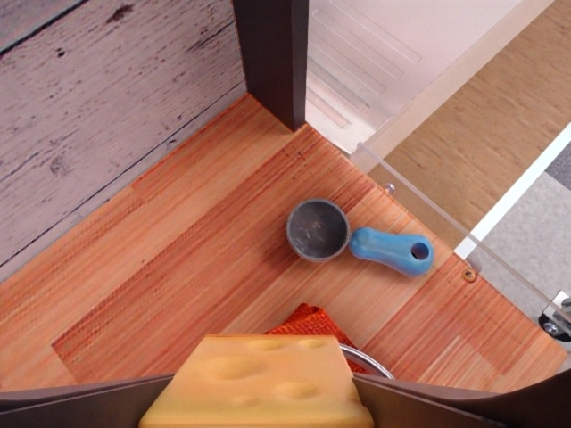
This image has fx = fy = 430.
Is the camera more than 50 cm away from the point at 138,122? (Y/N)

N

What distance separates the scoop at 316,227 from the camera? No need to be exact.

approximately 26 cm

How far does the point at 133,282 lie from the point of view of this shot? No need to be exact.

approximately 25 cm

